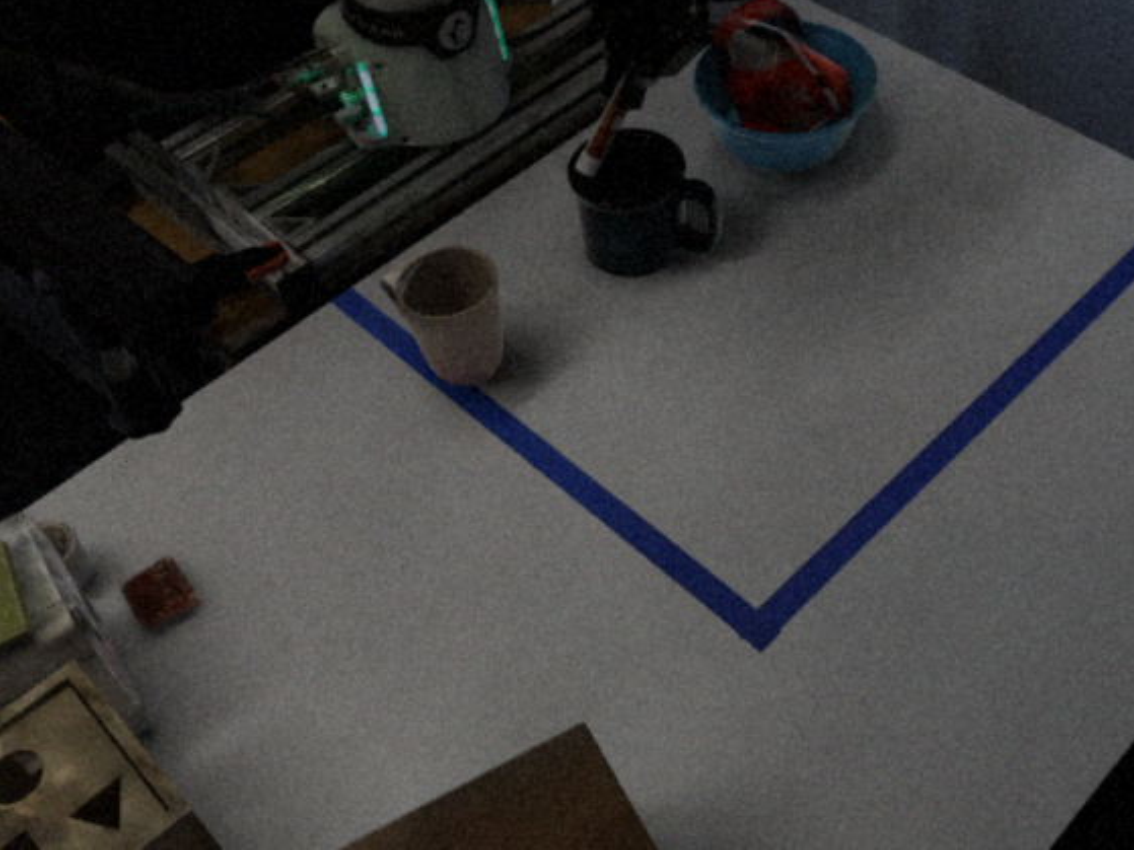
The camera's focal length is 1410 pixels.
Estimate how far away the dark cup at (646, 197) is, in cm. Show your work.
Physical size ≈ 11.4 cm
Edge pixels: (578, 220), (699, 180)
Size in the image = sqrt((699 - 578)^2 + (220 - 180)^2) = 127 px
Distance = focal length * physical size / size in the image = 1410 * 11.4 / 127 = 126.6 cm
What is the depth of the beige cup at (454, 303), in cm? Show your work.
Physical size ≈ 11.3 cm
Edge pixels: (424, 253), (495, 369)
Size in the image = sqrt((495 - 424)^2 + (369 - 253)^2) = 136 px
Distance = focal length * physical size / size in the image = 1410 * 11.3 / 136 = 117.2 cm
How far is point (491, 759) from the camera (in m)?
0.971
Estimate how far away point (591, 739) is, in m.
0.823
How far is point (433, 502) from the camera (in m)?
1.117
